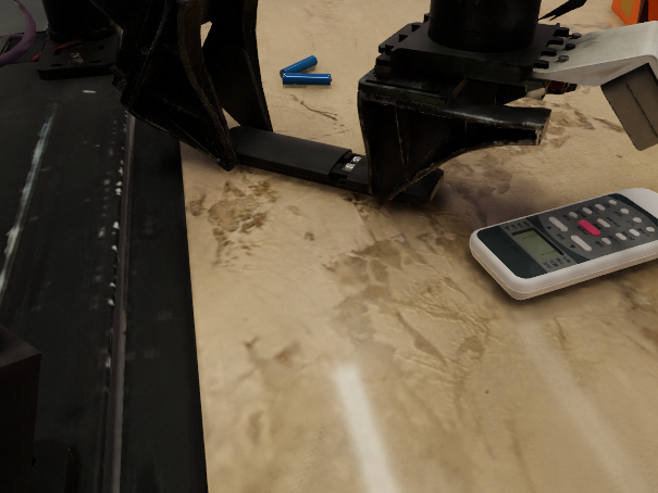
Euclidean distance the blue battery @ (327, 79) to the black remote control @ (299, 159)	15.3 cm
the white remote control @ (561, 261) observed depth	31.6 cm
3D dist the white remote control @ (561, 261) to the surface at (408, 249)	8.5 cm
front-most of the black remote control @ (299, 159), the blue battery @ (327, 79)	the black remote control
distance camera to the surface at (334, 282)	33.5 cm
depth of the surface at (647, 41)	28.3 cm
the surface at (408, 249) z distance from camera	35.6 cm
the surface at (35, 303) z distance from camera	32.0 cm
